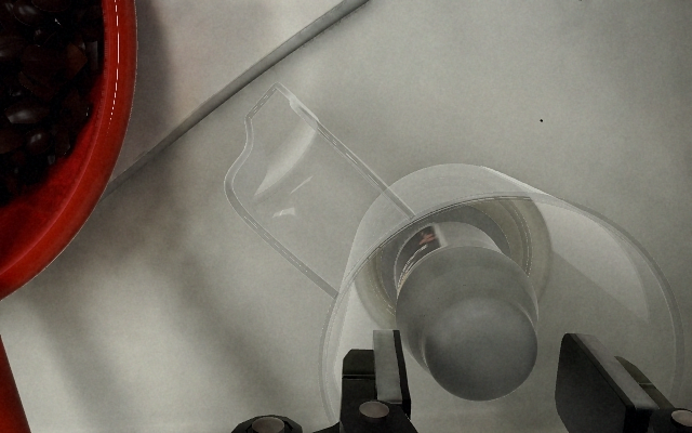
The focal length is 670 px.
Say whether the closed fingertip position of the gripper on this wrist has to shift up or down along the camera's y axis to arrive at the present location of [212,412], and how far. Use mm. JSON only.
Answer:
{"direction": "down", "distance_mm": 35}

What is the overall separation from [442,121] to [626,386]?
0.111 m

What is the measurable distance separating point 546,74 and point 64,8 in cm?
14.7

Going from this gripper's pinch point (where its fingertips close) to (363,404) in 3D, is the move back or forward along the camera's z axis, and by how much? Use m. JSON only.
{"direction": "back", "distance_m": 0.047}

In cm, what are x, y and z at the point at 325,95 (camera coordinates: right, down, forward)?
(-0.7, -3.9, 21.9)

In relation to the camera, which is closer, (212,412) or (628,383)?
(628,383)

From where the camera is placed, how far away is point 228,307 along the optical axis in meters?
0.238

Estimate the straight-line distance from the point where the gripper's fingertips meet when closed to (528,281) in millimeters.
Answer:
30

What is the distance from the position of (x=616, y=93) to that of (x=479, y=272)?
0.089 meters

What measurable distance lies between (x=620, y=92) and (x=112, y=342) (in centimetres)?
19.4

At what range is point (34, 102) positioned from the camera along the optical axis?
0.653 ft

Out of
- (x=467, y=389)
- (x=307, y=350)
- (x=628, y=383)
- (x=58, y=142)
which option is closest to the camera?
(x=628, y=383)

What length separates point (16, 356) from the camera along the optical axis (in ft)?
0.797

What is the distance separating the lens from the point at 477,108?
220 millimetres

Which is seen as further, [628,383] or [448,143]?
[448,143]

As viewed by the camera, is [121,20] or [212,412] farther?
[212,412]

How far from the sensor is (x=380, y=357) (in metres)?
0.144

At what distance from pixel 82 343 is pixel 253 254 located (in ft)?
0.234

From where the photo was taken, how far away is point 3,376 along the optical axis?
0.154 m

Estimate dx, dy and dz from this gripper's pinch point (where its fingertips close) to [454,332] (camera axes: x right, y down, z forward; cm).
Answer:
(-0.6, -0.9, -0.5)

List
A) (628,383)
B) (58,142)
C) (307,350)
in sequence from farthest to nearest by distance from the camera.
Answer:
(307,350) > (58,142) > (628,383)

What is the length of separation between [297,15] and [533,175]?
93 mm

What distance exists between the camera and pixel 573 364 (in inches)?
6.07

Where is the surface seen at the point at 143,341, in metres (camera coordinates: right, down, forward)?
(-0.073, 0.045, 0.241)

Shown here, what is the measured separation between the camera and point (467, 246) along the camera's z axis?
18.3 centimetres

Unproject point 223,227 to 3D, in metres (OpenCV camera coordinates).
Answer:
(-0.042, 0.004, 0.230)

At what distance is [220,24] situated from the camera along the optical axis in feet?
0.686
